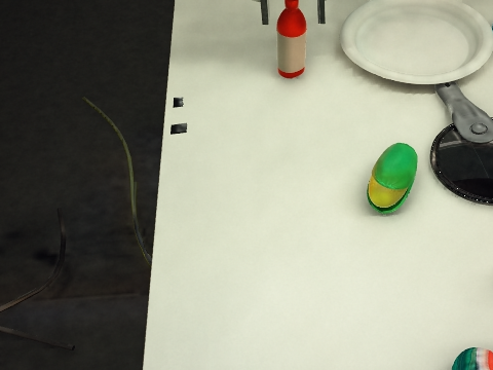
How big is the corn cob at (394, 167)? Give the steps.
Physical size ≈ 7.3 cm
Opposite edges: (380, 212), (403, 142)
Size in the image = sqrt((403 - 380)^2 + (212 - 142)^2) = 74 px
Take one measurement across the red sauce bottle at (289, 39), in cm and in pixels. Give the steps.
Physical size ≈ 3.2 cm
Opposite edges: (276, 39), (305, 39)
Size in the image = 305 - 276 = 29 px
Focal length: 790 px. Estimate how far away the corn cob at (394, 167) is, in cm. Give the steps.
Distance = focal length * physical size / size in the image = 790 * 7.3 / 74 = 77.9 cm
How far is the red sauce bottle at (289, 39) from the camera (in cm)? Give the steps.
Distance = focal length * physical size / size in the image = 790 * 3.2 / 29 = 87.2 cm
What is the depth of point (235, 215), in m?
0.746
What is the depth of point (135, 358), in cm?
152.2
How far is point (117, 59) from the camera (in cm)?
217.4
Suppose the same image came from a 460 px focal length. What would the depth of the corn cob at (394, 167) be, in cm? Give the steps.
Distance = focal length * physical size / size in the image = 460 * 7.3 / 74 = 45.4 cm
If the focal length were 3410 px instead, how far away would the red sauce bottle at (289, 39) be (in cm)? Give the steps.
Distance = focal length * physical size / size in the image = 3410 * 3.2 / 29 = 376.3 cm
